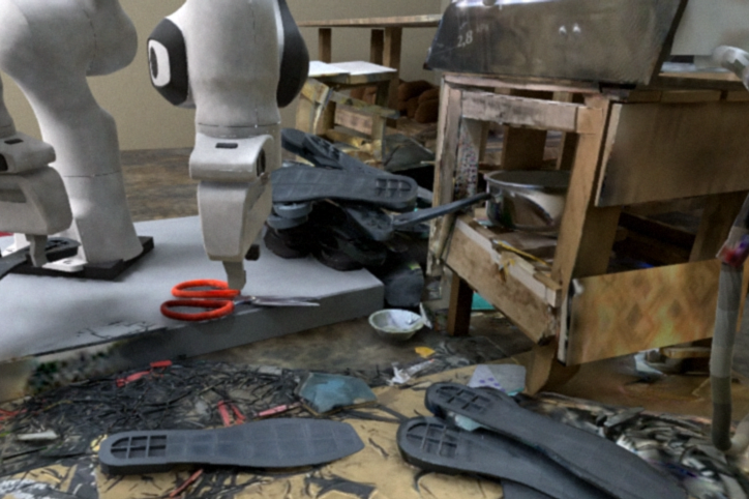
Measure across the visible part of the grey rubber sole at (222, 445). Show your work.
Physical size ≈ 28.3 cm
Opposite edges: (98, 452), (360, 438)
Apparent size = √((360 − 98)² + (452 − 438)²) = 262 px
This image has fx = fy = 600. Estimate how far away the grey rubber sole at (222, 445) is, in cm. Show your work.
Distance from the camera = focal length × physical size / apparent size = 600 × 28.3 / 262 = 64.8 cm
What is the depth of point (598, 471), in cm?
59.0
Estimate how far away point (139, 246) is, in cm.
103.5
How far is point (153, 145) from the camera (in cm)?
242.1
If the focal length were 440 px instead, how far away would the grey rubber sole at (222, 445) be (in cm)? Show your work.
Distance from the camera = focal length × physical size / apparent size = 440 × 28.3 / 262 = 47.5 cm
